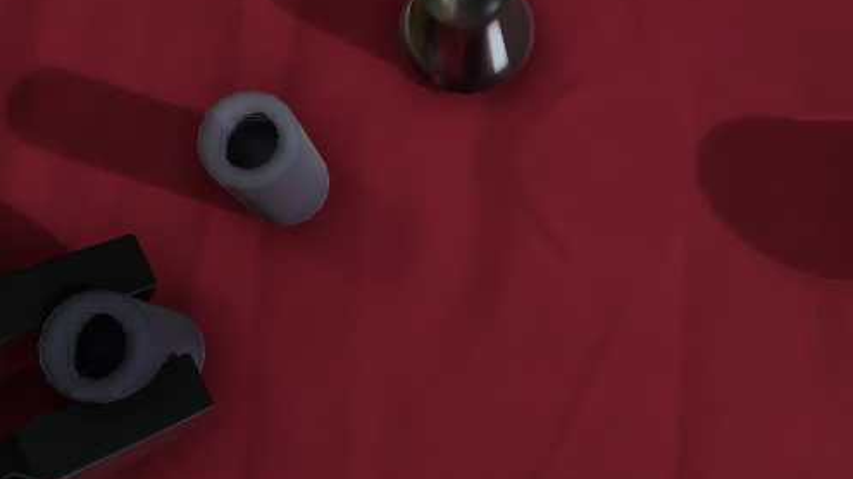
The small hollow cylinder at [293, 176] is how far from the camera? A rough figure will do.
That's 0.12 m.
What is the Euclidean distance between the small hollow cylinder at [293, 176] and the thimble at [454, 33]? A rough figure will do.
~0.03 m
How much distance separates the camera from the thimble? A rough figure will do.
Estimated at 0.13 m.
